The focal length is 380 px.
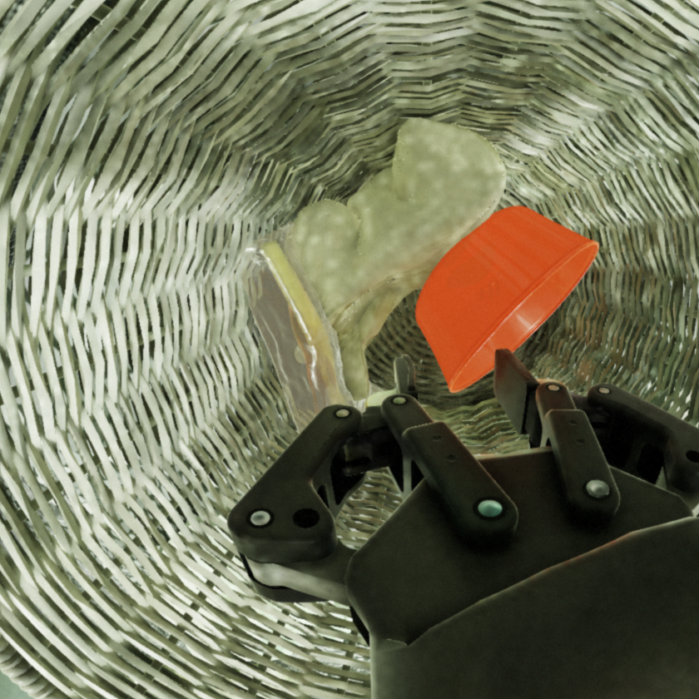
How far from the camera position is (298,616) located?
0.129 metres

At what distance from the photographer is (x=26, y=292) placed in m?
0.297

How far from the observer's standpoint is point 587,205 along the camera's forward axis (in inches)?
6.75

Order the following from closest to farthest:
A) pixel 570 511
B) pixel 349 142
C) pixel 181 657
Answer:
pixel 570 511 < pixel 181 657 < pixel 349 142

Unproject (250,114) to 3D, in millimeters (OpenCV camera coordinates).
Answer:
(-33, -74, 102)

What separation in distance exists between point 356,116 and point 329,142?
1.8 cm

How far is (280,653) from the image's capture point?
112 mm

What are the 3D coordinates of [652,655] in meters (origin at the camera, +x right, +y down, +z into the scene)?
(0.027, 0.030, 0.019)

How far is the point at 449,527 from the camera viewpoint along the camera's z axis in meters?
0.071

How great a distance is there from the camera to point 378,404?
13.0 cm

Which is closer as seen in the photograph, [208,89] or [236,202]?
[208,89]

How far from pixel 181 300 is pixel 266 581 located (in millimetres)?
106

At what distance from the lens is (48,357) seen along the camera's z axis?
83 mm

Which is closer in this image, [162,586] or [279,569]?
[279,569]

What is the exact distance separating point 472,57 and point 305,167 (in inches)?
3.45

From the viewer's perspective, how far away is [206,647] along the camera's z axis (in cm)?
10.2

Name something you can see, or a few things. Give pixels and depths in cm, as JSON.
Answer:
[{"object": "wicker basket", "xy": [307, 7], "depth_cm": 6.7}, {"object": "teddy bear", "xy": [349, 249], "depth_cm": 18.2}, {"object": "red container", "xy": [512, 282], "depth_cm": 14.8}]

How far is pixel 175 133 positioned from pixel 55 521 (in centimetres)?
11.8
